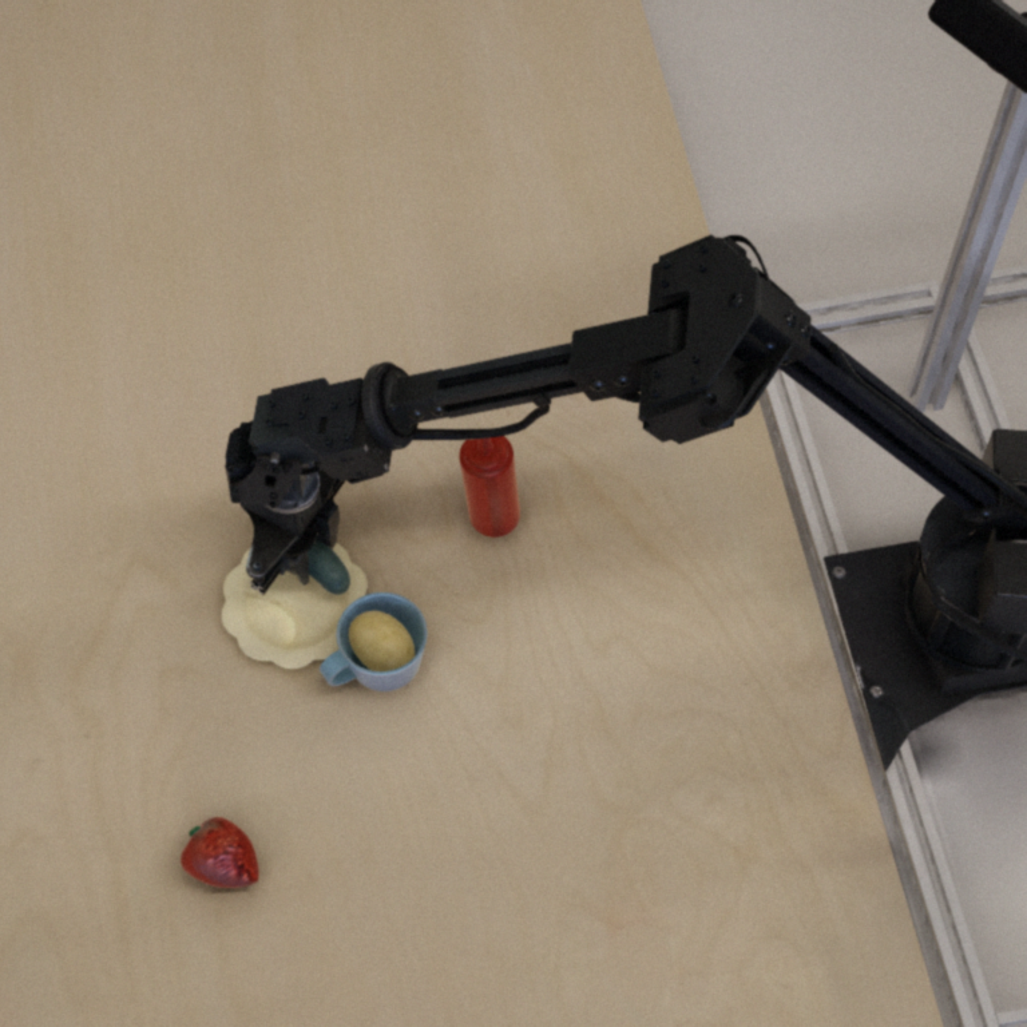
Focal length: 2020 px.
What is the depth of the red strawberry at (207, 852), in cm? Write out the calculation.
Actual span ≈ 4.4 cm
Opposite edges: (181, 852), (255, 852)
Apparent span = 255 − 181 = 74 px
Depth = focal length × actual span ÷ apparent span = 2020 × 4.4 ÷ 74 = 120.1 cm
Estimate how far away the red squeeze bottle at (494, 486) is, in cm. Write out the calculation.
Actual span ≈ 3.4 cm
Opposite edges: (465, 491), (517, 483)
Apparent span = √((517 − 465)² + (491 − 483)²) = 53 px
Depth = focal length × actual span ÷ apparent span = 2020 × 3.4 ÷ 53 = 129.6 cm
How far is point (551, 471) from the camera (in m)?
1.363
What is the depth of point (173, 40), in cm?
157.3
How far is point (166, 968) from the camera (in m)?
1.217
